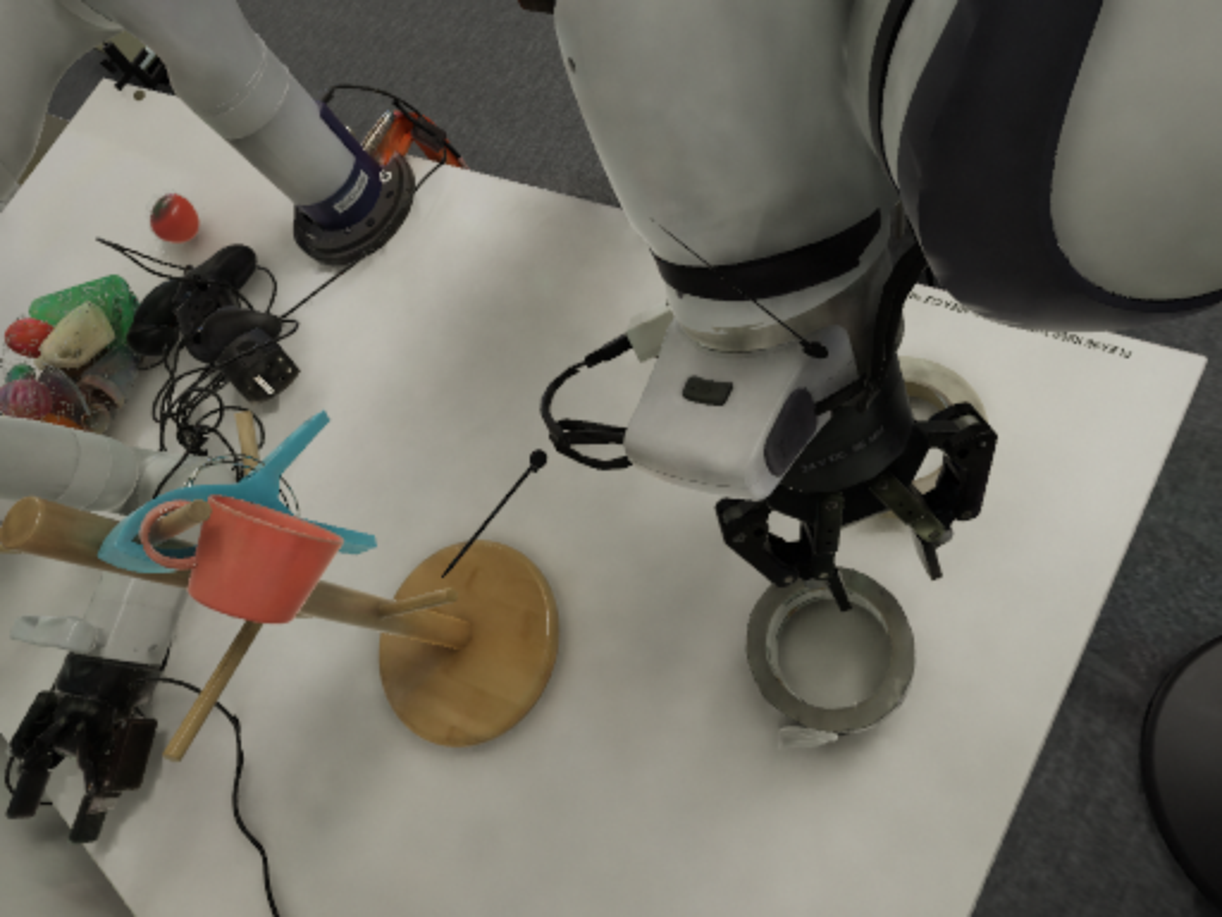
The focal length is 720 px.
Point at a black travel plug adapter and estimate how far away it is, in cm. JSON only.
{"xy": [261, 376], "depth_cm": 74.4}
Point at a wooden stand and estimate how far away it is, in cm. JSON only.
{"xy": [461, 641], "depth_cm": 56.5}
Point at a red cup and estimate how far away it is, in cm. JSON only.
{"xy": [270, 576], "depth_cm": 29.4}
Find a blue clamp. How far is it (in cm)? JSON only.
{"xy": [258, 483], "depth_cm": 34.8}
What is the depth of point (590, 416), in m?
0.627
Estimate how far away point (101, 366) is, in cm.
83.7
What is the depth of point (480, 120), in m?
1.967
